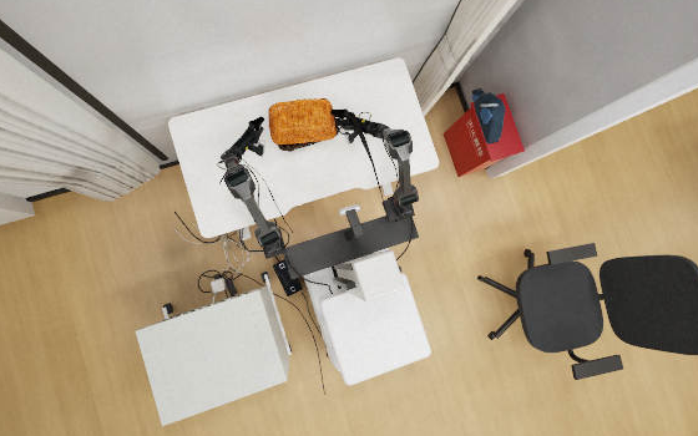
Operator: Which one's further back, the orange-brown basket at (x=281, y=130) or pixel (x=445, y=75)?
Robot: pixel (x=445, y=75)
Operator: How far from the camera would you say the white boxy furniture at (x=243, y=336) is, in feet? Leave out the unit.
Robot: 7.2
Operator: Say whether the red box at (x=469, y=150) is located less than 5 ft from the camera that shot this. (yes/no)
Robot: No
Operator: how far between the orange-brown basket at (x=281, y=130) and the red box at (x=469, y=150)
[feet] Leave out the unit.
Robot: 4.2
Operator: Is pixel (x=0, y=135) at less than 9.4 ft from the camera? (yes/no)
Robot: Yes
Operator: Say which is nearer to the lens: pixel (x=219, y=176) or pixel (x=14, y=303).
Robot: pixel (x=219, y=176)
